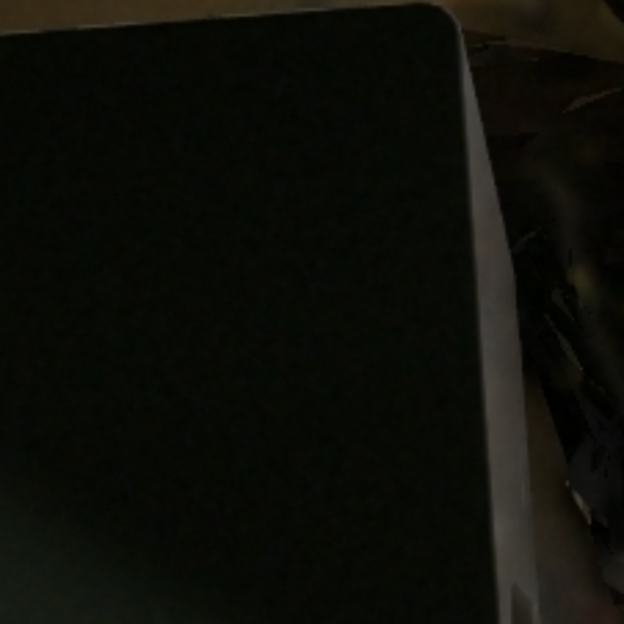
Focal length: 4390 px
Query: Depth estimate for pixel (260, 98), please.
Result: About 65.6 centimetres.
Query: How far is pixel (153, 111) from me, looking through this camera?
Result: About 65.7 centimetres.
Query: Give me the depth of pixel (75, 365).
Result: About 65.2 centimetres.
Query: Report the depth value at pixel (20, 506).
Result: About 65.0 centimetres.
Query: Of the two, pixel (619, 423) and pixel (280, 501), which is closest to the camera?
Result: Pixel (280, 501).
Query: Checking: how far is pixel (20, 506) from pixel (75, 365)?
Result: About 2.2 centimetres.
